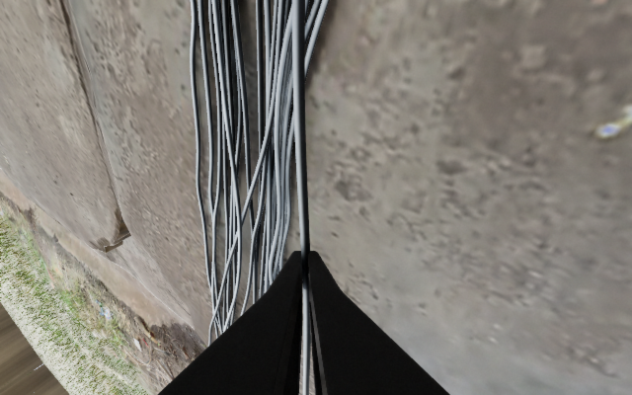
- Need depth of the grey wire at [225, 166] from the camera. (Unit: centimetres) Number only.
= 23.1
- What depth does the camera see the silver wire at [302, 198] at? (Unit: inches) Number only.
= 3.8
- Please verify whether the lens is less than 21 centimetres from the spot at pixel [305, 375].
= Yes
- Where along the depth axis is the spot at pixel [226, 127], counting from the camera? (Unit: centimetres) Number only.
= 19.3
